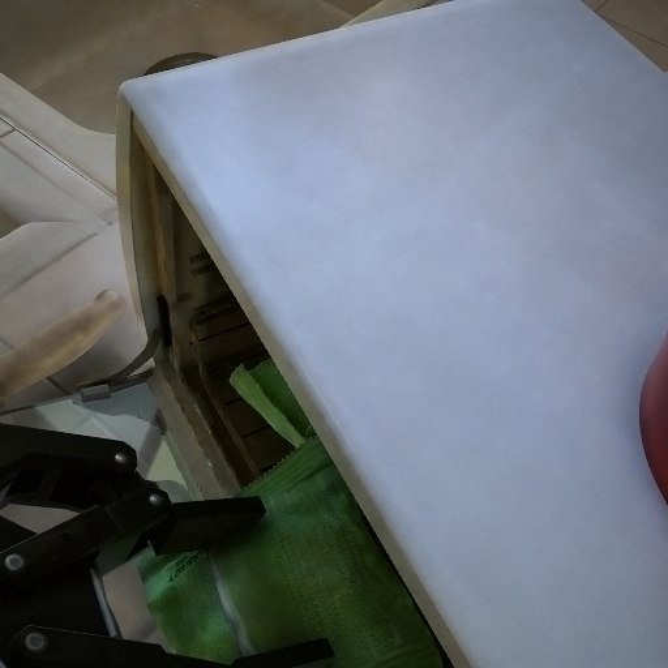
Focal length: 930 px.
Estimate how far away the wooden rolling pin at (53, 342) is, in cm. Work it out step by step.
Actual size ~ 2.2 cm
Endpoints: (44, 330), (69, 363)
Apparent size = sqrt((69 - 44)**2 + (363 - 330)**2) = 41 px
Depth = focal length * actual size / apparent size = 930 * 2.2 / 41 = 49.9 cm
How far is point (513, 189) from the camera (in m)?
0.344
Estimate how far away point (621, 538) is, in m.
0.257
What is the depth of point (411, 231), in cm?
32.6
